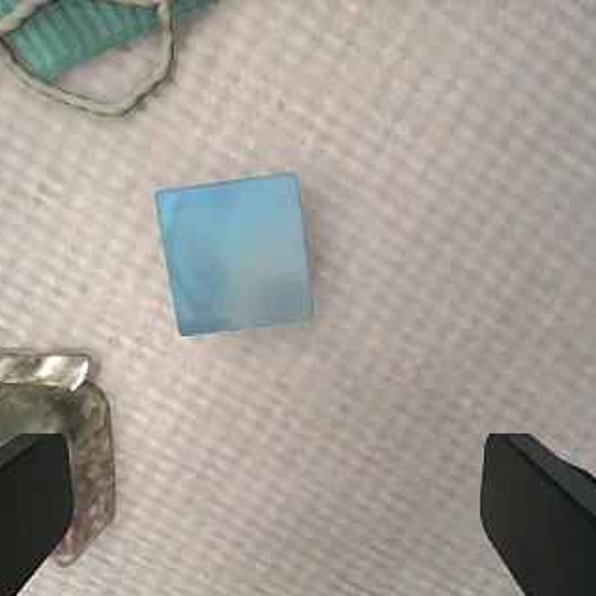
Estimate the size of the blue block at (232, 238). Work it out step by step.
True span: about 5.1 cm
Edges: (225, 181), (245, 328)
Span in the image = sqrt((245 - 225)^2 + (328 - 181)^2) = 148 px
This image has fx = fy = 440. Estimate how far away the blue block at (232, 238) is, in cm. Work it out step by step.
Depth = focal length * true span / span in the image = 440 * 5.1 / 148 = 15.2 cm
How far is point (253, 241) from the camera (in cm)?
15.2
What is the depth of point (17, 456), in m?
0.076
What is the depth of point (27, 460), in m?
0.077
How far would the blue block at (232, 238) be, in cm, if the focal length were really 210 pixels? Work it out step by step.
Depth = focal length * true span / span in the image = 210 * 5.1 / 148 = 7.2 cm
